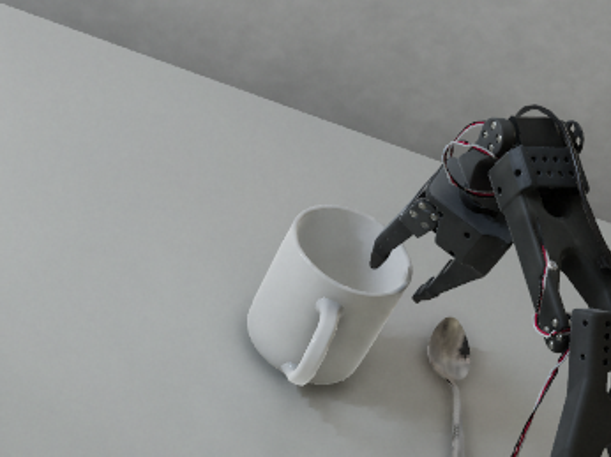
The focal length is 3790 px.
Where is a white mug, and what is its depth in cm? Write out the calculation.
Pixel: (336, 306)
Opposite edges: (279, 370), (373, 217)
Size in pixels = √((373 − 279)² + (370 − 217)²) = 180 px
Physical size ≈ 11.8 cm
Distance from the camera = focal length × physical size ÷ size in pixels = 3790 × 11.8 ÷ 180 = 248.5 cm
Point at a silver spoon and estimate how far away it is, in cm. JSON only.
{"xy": [445, 341], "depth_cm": 256.1}
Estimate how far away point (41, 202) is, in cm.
249.5
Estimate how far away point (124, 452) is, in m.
2.34
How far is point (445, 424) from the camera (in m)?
2.51
